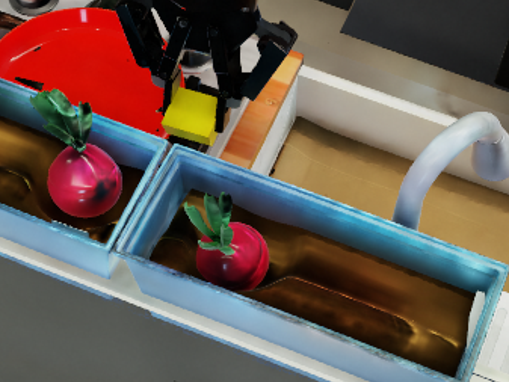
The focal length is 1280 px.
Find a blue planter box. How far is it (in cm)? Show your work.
Location: (331, 257)
Opposite edges: (134, 209), (484, 341)
Apparent size = sqrt((484 - 134)^2 + (341 - 209)^2) = 374 px
Real size ≈ 26.6 cm
Distance from the camera = focal length * real size / apparent size = 1280 * 26.6 / 374 = 91.0 cm
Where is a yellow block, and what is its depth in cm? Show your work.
Location: (198, 124)
Opposite edges: (167, 108), (215, 122)
Apparent size = sqrt((215 - 167)^2 + (122 - 108)^2) = 50 px
Real size ≈ 4.1 cm
Distance from the camera = focal length * real size / apparent size = 1280 * 4.1 / 50 = 105.0 cm
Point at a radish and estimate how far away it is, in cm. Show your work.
Location: (231, 258)
Opposite edges: (197, 248), (261, 235)
Apparent size = sqrt((261 - 197)^2 + (248 - 235)^2) = 65 px
Real size ≈ 4.7 cm
Distance from the camera = focal length * real size / apparent size = 1280 * 4.7 / 65 = 92.6 cm
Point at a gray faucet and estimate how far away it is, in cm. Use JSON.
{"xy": [493, 141], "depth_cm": 93.1}
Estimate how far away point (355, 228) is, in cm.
92.8
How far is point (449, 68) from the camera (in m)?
1.875
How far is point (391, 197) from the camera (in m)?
1.221
